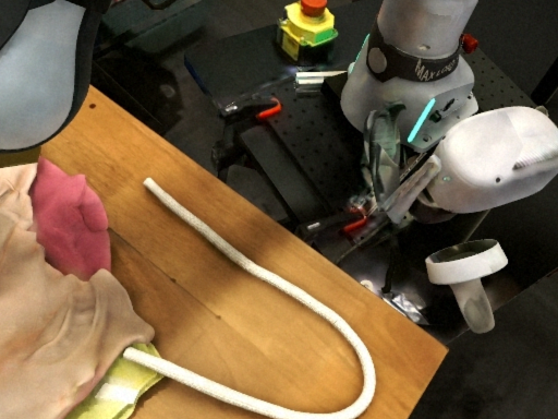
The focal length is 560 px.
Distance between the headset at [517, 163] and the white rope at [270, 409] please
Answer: 14.2 inches.
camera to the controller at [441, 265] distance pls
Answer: 24.6 inches.
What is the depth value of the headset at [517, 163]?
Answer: 23.2 inches.
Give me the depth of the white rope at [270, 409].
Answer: 22.1 inches.
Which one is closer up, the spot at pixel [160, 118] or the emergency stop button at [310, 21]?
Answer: The emergency stop button at [310, 21].
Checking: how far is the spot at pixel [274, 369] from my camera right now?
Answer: 23.8 inches.
